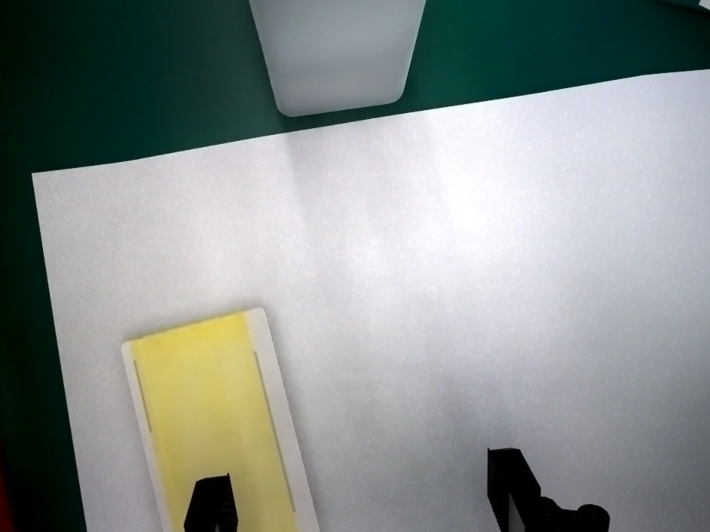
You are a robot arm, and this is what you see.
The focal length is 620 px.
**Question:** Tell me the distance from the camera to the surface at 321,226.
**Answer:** Close to 23cm.

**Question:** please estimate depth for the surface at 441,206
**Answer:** It's roughly 23cm from the lens.

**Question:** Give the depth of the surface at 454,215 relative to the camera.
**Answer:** The depth is 23cm.

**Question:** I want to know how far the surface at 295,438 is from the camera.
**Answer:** About 22cm.

